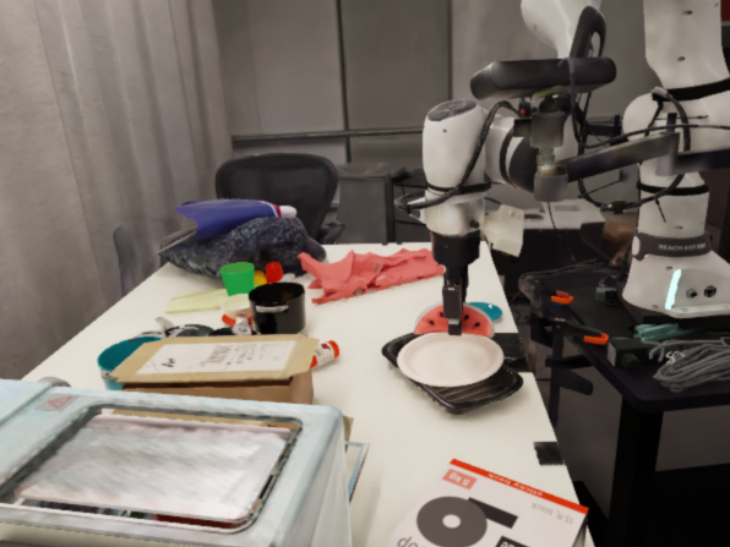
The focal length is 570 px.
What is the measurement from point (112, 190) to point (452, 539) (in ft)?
5.436

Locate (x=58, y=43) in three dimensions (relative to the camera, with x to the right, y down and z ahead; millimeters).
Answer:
(-839, -630, 1579)

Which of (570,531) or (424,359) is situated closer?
(570,531)

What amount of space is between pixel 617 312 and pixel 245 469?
932mm

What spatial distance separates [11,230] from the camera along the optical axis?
1.367m

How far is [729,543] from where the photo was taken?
4.296 ft

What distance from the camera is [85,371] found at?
3.475 ft

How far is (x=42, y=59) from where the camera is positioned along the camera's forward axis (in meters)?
1.497

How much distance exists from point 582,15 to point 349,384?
65.3cm

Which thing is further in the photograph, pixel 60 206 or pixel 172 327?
pixel 60 206

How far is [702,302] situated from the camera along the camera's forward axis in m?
1.049

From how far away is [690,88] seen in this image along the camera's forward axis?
2.989 ft

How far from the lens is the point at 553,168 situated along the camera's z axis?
24.68 inches

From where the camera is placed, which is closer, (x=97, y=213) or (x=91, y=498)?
(x=91, y=498)

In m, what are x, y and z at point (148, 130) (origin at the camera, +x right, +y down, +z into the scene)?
(-0.824, -0.546, 2.193)

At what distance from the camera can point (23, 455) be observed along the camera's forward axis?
494mm

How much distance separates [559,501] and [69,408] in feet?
1.681
